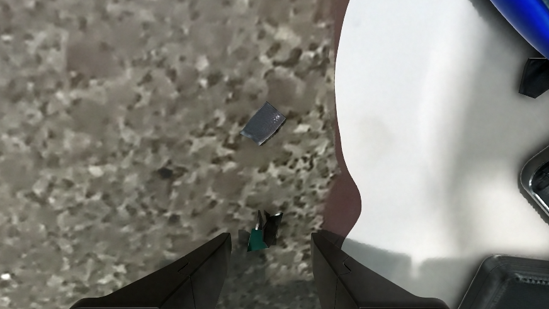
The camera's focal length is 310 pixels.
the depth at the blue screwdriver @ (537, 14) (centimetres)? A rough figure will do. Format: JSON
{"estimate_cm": 11}

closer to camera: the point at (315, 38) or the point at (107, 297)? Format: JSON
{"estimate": "point at (107, 297)"}

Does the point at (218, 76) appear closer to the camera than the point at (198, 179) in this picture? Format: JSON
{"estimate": true}

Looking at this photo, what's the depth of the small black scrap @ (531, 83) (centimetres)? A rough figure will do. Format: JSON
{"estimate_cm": 14}

